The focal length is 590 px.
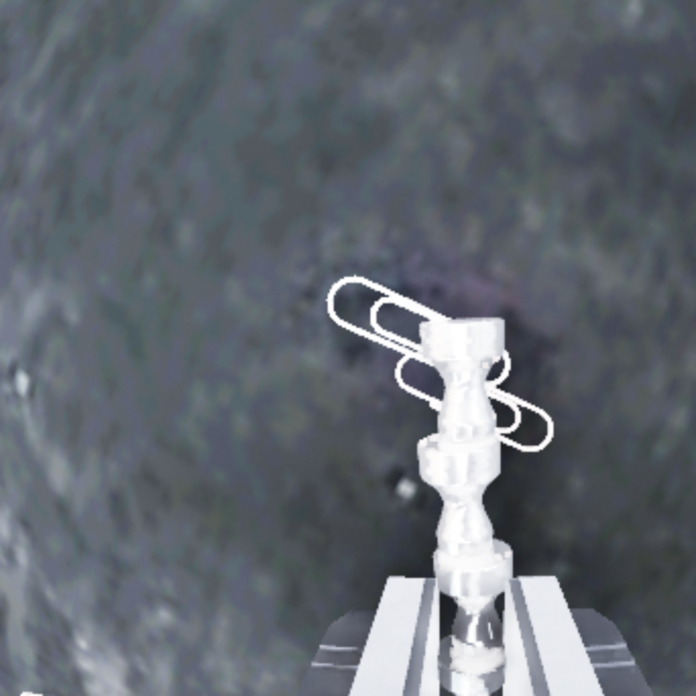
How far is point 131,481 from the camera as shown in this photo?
105mm

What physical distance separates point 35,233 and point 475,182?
8.6cm

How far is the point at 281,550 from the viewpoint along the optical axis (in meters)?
0.100

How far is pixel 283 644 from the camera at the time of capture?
0.331 ft

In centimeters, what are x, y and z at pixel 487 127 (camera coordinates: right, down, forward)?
(2.2, -3.7, 9.0)

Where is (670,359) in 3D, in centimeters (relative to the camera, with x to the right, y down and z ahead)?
(5.2, 0.1, 8.6)

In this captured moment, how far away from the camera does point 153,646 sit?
10.7cm

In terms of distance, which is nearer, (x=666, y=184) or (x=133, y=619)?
(x=666, y=184)

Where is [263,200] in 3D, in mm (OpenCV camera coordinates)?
(-15, -25, 98)

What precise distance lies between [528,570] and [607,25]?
9.7 centimetres

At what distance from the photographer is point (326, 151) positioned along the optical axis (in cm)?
9.6

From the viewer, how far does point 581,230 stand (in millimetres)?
88

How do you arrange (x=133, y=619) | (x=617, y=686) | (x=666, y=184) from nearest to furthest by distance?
(x=617, y=686), (x=666, y=184), (x=133, y=619)

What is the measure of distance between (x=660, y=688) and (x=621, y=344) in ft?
0.223

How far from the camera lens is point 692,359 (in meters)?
0.085

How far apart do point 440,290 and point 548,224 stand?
20mm

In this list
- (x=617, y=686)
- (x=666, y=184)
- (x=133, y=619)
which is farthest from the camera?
(x=133, y=619)

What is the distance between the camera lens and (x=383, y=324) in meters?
0.095

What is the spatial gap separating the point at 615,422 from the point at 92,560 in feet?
0.341

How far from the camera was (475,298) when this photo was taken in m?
0.092
